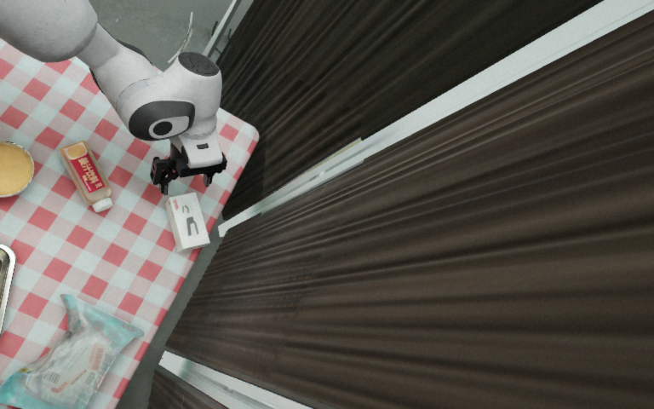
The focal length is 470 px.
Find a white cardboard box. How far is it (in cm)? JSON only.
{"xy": [183, 213], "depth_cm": 107.2}
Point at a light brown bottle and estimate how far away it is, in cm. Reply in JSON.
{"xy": [94, 182], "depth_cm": 101.4}
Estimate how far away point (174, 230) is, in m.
1.083
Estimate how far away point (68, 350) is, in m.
0.920
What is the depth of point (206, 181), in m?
1.037
